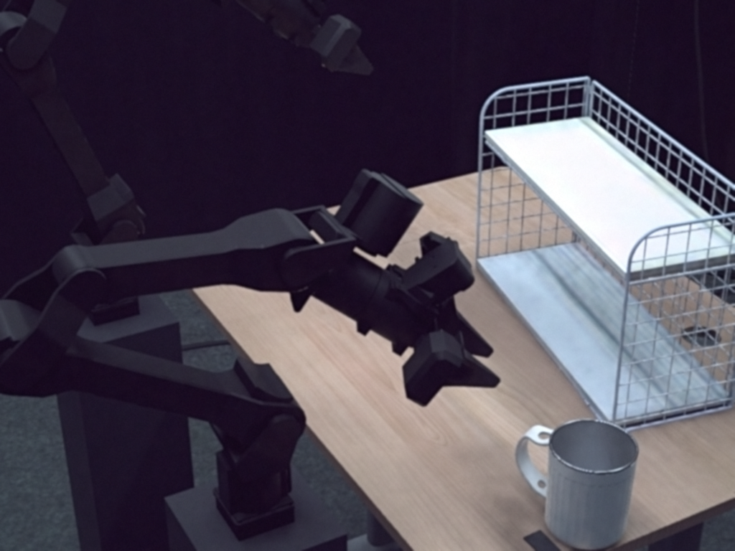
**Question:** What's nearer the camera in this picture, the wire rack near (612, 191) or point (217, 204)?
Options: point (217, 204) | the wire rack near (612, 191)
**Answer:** the wire rack near (612, 191)

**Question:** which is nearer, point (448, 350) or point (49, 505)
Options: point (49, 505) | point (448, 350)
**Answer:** point (448, 350)

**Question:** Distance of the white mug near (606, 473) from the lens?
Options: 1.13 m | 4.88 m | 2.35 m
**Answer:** 1.13 m

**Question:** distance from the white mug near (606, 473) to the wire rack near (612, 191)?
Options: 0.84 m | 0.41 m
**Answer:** 0.41 m

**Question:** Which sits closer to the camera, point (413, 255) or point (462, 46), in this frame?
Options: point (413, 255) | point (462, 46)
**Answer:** point (413, 255)

